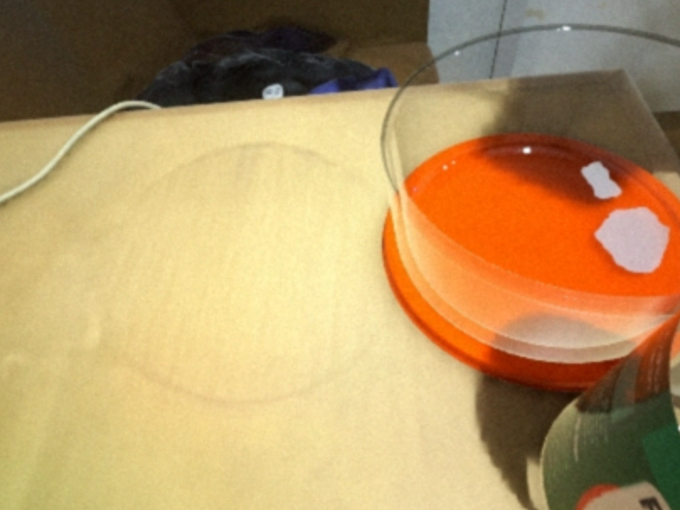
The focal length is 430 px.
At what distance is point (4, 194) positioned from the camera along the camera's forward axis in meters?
0.299

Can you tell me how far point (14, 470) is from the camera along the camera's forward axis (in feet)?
0.643

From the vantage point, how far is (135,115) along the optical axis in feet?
1.124

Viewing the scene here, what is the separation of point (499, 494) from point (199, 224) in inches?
8.37

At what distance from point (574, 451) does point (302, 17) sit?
1.020m

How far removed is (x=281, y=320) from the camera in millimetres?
224

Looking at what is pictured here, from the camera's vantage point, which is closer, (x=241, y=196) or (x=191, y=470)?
(x=191, y=470)

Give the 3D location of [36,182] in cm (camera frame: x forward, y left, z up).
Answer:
(30.6, 22.1, 5.3)

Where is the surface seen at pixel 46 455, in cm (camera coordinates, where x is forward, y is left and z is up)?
(19.8, 13.8, -9.4)

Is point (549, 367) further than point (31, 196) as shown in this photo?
No

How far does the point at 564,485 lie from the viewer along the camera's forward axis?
13.9cm

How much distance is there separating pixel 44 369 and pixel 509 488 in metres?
0.231

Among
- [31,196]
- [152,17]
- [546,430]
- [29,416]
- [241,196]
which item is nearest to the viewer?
[546,430]

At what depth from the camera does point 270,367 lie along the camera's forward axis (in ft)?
0.690

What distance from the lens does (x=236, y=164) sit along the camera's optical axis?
296 millimetres

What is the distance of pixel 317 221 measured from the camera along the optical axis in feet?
0.849

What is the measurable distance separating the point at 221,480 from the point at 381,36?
1005mm
